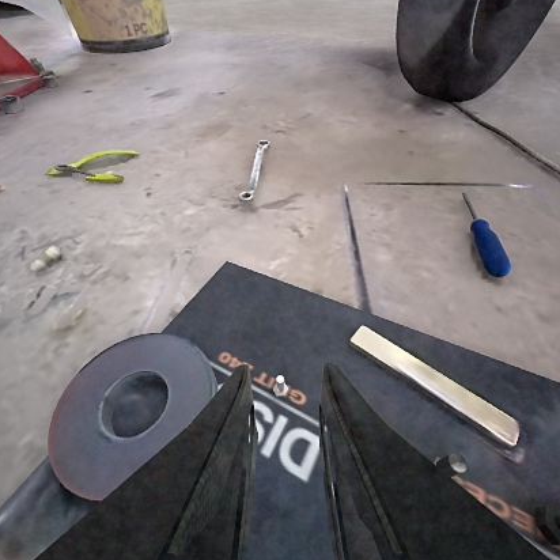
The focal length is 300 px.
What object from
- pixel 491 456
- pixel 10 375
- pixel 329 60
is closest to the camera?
pixel 491 456

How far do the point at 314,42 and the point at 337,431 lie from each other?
3.766ft

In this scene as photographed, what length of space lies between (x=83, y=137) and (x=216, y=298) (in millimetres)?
433

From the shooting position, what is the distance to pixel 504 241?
0.992 feet

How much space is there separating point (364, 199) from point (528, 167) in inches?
9.33

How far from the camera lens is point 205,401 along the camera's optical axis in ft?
0.604

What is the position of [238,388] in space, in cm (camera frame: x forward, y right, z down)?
(8.0, -1.1, 2.8)

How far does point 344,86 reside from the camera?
628 millimetres

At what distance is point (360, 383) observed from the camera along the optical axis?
8.06 inches

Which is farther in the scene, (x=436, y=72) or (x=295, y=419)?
(x=436, y=72)

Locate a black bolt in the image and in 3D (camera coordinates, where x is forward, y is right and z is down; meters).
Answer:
(553, 529), at (0.147, 0.130, 0.118)

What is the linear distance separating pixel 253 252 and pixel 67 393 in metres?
0.182

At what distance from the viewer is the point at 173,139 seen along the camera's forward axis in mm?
472

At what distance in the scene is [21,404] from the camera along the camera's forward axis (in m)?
0.204

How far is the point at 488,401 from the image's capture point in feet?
0.643

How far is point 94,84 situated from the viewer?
669 millimetres

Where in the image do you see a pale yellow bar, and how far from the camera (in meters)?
(494, 419), 0.183 meters

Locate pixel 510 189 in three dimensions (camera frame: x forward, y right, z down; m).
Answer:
(0.362, 0.280, -0.111)
